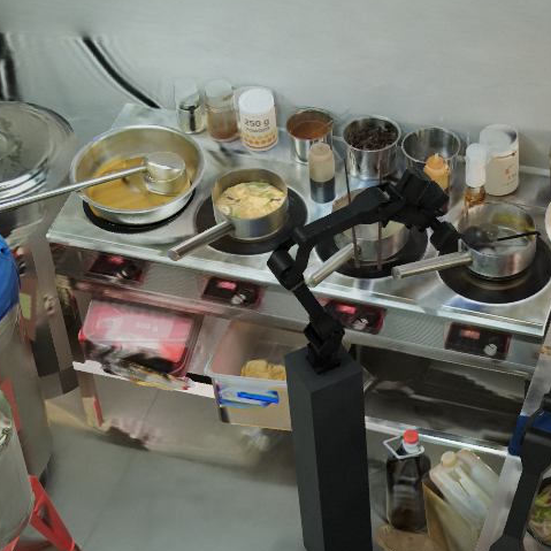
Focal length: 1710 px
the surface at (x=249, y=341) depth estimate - 4.69 metres
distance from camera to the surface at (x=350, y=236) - 4.29 metres
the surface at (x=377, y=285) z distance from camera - 4.29 metres
